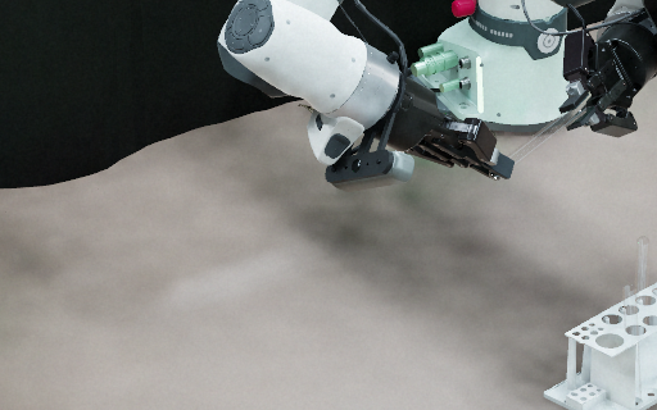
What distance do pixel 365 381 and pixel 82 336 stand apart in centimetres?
34.3

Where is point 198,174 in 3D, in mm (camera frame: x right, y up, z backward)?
(-164, 38, -4655)

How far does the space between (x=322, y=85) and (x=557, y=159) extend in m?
0.871

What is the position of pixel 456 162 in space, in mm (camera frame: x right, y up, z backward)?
(138, 47, -4009)

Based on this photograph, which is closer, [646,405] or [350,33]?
[646,405]

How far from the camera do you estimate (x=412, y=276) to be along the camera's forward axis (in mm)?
4426

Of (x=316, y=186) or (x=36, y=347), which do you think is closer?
(x=36, y=347)

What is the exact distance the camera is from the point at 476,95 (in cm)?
474.7

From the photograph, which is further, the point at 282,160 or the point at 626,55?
the point at 282,160

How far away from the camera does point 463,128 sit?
3938 millimetres

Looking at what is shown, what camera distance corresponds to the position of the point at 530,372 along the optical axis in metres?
4.230

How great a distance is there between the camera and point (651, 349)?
13.729 ft

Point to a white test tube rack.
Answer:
(612, 381)

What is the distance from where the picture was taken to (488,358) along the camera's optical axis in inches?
167.64

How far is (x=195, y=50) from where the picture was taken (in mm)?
4716

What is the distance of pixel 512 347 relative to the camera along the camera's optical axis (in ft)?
14.035

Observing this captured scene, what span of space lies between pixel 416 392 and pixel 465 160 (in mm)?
320

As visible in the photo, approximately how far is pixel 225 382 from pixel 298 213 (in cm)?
40.8
